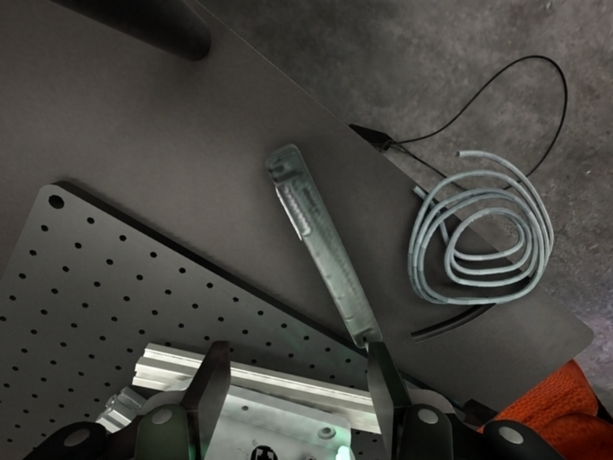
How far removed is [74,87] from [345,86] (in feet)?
2.67

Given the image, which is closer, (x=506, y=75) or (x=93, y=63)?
(x=93, y=63)

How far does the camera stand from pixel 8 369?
276 mm

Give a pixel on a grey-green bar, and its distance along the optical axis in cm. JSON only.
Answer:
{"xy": [287, 170], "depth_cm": 19.4}

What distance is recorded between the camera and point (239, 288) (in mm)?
256

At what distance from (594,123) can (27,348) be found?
1.45 metres

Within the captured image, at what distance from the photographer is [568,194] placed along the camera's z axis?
1059 mm

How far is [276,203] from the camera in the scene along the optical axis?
9.54 inches

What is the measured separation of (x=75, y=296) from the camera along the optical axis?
25.1cm

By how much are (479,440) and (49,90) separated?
0.971 feet

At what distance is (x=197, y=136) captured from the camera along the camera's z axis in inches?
8.67

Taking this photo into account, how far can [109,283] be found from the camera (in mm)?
248

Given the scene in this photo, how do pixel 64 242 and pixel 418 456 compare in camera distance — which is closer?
pixel 418 456

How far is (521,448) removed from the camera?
0.07m

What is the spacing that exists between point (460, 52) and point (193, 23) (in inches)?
38.16

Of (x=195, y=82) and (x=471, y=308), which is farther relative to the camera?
(x=471, y=308)

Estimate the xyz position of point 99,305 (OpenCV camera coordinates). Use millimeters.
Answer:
(-177, 65, 255)

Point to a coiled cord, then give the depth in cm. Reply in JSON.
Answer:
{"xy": [540, 236], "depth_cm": 25.4}

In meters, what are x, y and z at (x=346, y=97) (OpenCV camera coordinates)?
(0.120, -0.401, 0.905)
